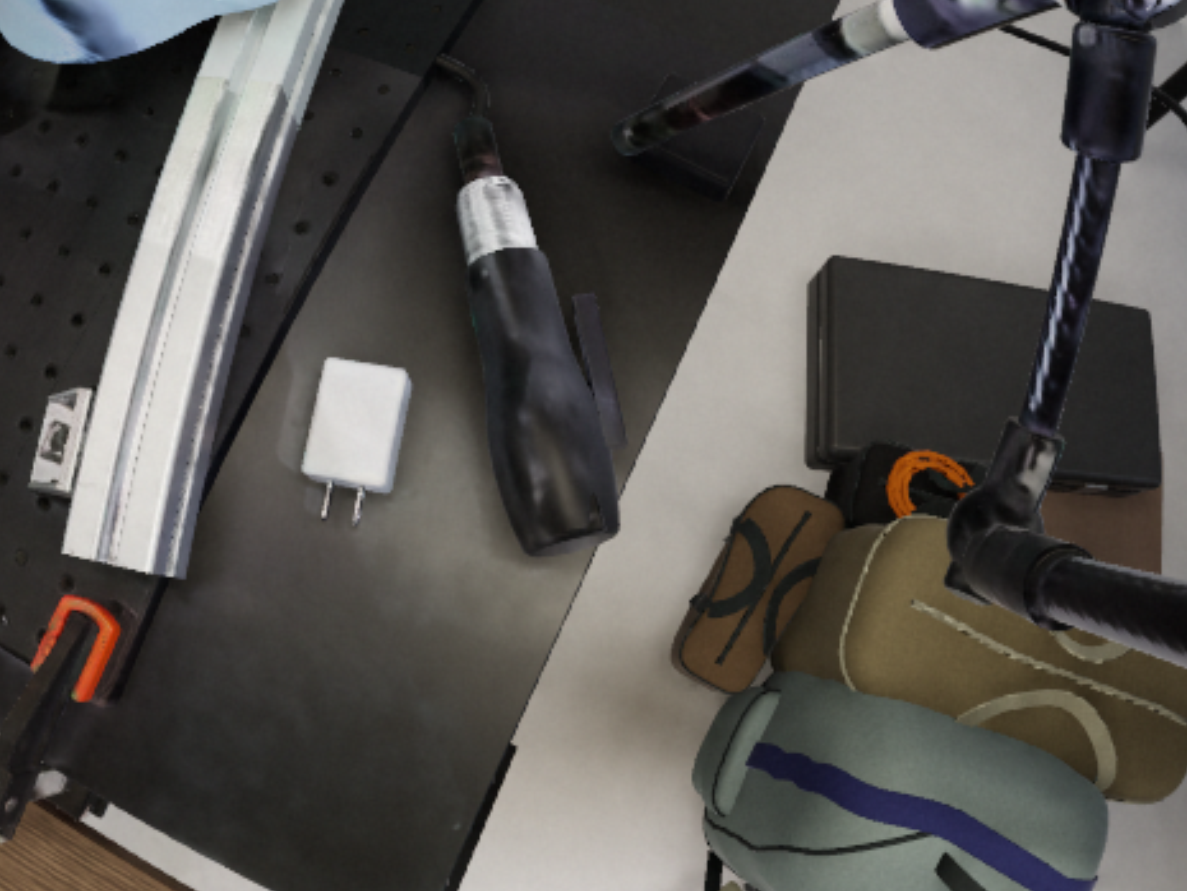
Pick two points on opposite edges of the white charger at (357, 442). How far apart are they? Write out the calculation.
Physical size ~ 3.6 cm
Edges: (309, 433), (397, 451)
Size in pixels = sqrt((397 - 309)**2 + (451 - 433)**2) = 90 px
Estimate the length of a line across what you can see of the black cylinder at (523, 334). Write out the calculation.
Physical size ~ 4.8 cm
Edges: (477, 344), (599, 319)
Size in pixels = sqrt((599 - 477)**2 + (344 - 319)**2) = 125 px
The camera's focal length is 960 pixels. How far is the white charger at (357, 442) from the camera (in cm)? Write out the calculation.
Depth = focal length * physical size / size in pixels = 960 * 3.6 / 90 = 38.4 cm
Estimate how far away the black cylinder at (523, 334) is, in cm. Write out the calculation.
Depth = focal length * physical size / size in pixels = 960 * 4.8 / 125 = 36.9 cm
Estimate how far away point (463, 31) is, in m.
0.420
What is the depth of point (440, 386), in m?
0.390
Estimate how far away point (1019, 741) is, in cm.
83.5
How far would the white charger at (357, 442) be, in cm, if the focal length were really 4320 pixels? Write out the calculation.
Depth = focal length * physical size / size in pixels = 4320 * 3.6 / 90 = 172.8 cm
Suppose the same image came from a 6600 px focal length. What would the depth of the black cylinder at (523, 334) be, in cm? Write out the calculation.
Depth = focal length * physical size / size in pixels = 6600 * 4.8 / 125 = 253.4 cm
